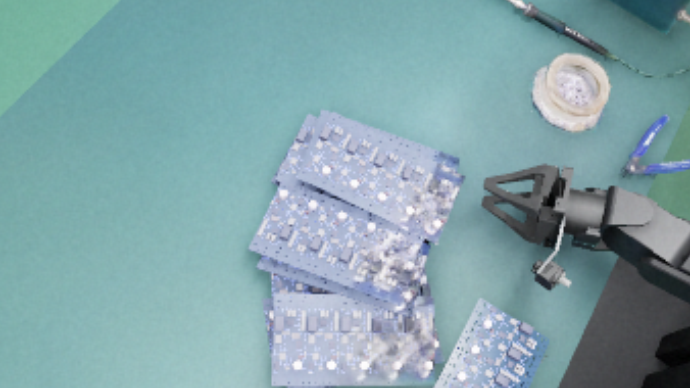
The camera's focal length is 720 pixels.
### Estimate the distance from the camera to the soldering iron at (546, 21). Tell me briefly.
About 106.9 centimeters.

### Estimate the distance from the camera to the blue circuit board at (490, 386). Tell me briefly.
About 85.2 centimeters.

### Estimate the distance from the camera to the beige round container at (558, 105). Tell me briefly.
About 98.5 centimeters.

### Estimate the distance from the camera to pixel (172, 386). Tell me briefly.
About 80.5 centimeters.

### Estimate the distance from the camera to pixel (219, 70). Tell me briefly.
About 96.6 centimeters.

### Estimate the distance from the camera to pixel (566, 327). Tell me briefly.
About 90.0 centimeters.

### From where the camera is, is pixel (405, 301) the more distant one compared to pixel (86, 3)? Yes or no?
No.

